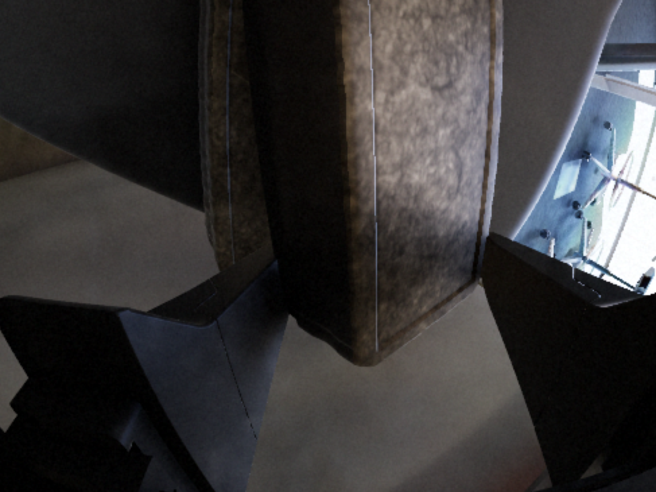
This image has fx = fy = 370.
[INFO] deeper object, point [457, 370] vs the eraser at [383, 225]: point [457, 370]
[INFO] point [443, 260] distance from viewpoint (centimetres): 8.9
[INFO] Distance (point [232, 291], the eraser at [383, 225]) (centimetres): 3.2
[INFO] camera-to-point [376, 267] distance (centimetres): 7.3
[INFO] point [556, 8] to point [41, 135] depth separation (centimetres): 7.2
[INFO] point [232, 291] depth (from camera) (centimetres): 7.1
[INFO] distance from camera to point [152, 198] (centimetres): 52.6
